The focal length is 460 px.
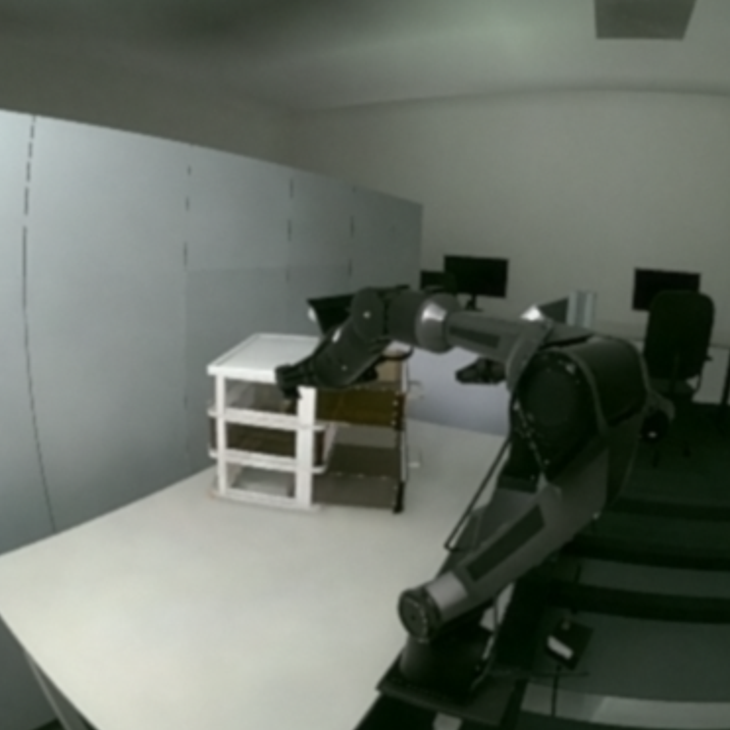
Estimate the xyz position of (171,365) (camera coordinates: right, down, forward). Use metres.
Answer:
(-0.451, 0.014, 1.025)

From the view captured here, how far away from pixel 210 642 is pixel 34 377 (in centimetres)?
56.9

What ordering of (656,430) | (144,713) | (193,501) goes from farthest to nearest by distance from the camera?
(193,501)
(656,430)
(144,713)

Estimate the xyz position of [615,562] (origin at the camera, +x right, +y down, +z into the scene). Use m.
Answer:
(0.503, 0.420, 0.797)

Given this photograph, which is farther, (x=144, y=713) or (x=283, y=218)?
(x=283, y=218)

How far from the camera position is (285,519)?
2.870 feet

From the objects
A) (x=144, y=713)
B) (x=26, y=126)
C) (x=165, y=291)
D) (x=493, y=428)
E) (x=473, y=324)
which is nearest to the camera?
(x=473, y=324)

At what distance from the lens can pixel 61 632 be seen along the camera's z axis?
477 millimetres

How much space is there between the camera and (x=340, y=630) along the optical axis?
602mm

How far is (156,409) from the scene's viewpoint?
39.58 inches

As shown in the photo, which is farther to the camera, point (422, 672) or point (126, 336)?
point (126, 336)

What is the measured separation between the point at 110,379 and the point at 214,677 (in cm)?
64.5

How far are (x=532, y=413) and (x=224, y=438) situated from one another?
2.335 feet

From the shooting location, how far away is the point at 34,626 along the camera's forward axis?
1.531 ft

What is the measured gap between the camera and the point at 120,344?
885 millimetres

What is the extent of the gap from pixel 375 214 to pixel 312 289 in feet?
1.789

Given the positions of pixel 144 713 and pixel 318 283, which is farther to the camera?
pixel 318 283

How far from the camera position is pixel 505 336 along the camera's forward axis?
0.340 meters

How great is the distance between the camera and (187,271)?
1009 mm

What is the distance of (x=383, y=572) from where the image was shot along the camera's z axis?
0.742 metres

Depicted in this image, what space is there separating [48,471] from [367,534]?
644 millimetres

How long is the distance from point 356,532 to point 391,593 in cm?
18.0

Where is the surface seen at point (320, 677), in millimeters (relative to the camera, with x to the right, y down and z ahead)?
(-45, 414, 512)
